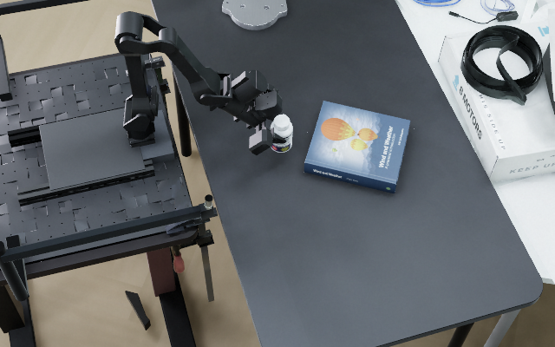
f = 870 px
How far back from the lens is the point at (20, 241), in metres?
2.03 m

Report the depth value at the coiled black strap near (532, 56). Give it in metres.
2.32 m

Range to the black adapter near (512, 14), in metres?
2.57 m

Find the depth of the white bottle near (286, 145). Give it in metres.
2.18 m

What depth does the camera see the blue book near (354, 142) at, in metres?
2.23 m

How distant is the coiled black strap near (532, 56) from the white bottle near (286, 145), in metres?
0.71 m

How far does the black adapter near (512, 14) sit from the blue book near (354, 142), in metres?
0.72 m

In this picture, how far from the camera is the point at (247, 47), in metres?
2.46 m

